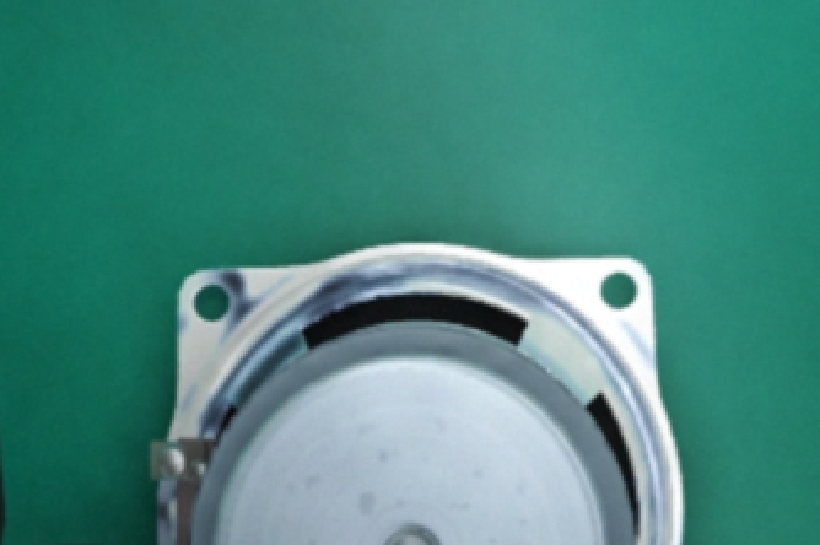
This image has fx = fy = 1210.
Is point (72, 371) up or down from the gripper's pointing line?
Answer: Down.
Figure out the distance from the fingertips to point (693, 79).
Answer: 9.2 cm.
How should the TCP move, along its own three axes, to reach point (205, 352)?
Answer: 4.1 cm left, 2.3 cm down and 7.3 cm forward.
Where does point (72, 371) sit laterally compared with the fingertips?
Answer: 5.9 cm left.
